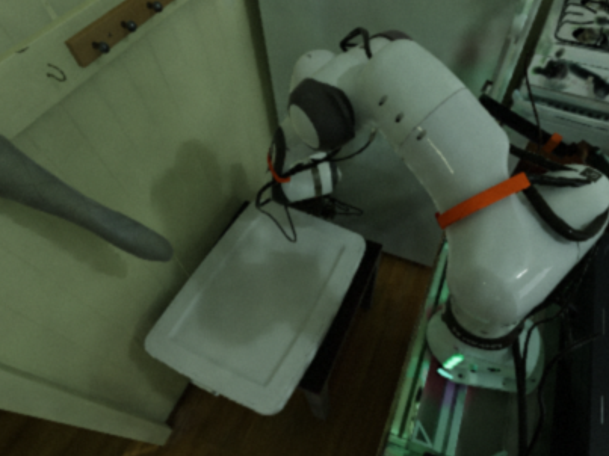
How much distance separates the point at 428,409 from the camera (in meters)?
0.654

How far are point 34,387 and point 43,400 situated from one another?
0.170ft

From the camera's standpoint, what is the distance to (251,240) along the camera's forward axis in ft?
3.739

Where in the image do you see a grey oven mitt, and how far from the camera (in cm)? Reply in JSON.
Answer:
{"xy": [29, 189], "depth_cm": 58.7}

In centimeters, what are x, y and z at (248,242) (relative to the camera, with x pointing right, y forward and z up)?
(-16.0, 113.7, -5.6)

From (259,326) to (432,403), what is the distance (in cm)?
48.2

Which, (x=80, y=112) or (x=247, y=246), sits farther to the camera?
(x=247, y=246)

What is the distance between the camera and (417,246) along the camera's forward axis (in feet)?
5.181

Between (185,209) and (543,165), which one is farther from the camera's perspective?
(185,209)

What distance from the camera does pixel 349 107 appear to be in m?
0.501

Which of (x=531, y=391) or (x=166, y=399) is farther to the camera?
(x=166, y=399)

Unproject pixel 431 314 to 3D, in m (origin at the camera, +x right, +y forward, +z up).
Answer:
(0.278, 0.746, -0.193)

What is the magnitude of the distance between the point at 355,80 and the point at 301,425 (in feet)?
4.111

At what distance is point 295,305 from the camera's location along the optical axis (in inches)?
38.98

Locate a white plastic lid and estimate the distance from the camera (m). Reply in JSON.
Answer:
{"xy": [290, 305], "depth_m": 0.991}

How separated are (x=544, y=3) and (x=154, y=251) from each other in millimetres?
1700

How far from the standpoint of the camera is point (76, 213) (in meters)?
0.619

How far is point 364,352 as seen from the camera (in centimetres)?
146.3

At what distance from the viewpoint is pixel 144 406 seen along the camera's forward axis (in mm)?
1219
